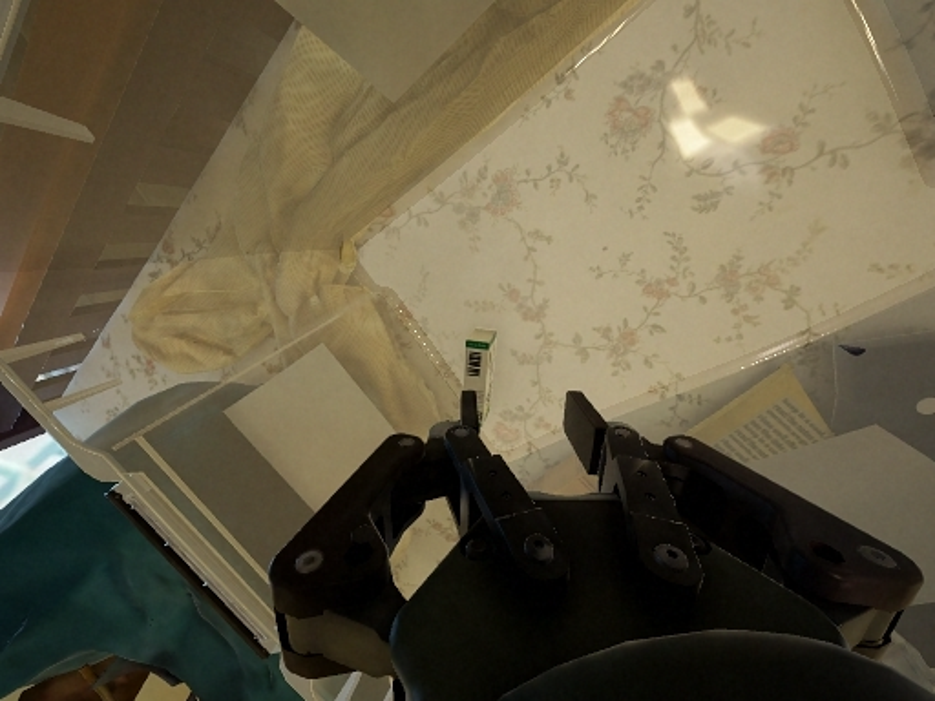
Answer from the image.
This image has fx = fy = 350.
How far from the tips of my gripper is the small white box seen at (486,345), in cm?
16.9
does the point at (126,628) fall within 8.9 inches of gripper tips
No
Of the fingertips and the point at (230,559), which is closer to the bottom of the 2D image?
The point at (230,559)
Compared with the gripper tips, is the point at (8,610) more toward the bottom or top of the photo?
Bottom
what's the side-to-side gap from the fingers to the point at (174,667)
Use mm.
239 left
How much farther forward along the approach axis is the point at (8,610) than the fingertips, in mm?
25
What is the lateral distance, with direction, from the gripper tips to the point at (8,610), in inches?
13.0 left
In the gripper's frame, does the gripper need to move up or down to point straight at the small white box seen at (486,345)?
down
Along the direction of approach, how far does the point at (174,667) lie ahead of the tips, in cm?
2.8
